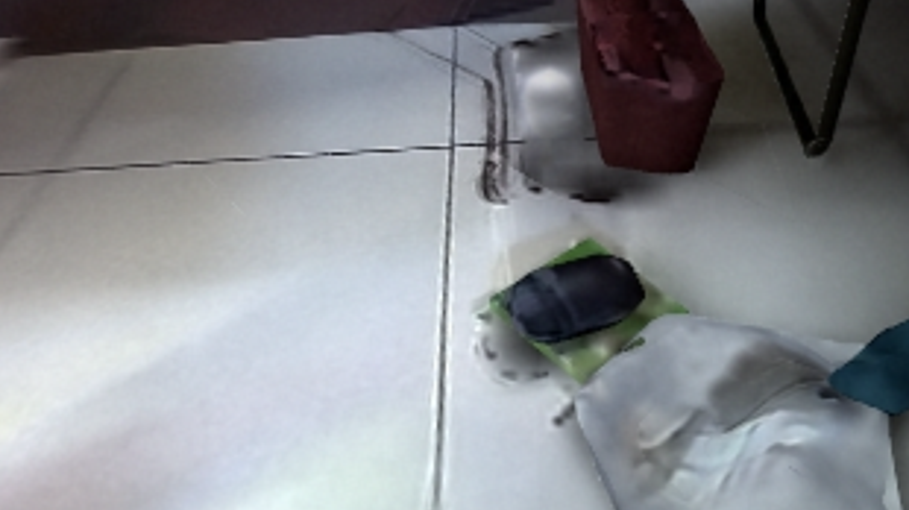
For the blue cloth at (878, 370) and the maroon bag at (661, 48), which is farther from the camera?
the maroon bag
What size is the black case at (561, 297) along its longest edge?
9.7 centimeters
